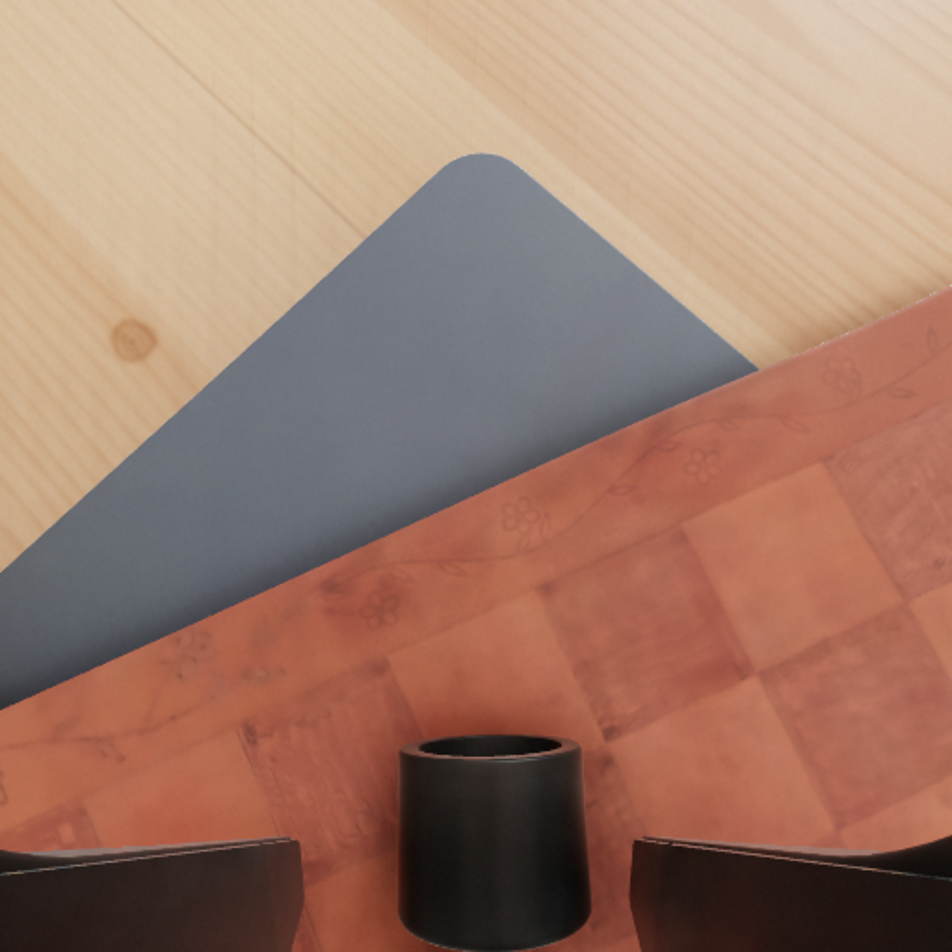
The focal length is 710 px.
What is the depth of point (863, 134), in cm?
15.4
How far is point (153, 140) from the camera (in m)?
0.161
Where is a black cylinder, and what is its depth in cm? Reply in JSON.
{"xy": [501, 869], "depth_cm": 9.5}
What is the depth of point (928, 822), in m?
0.121
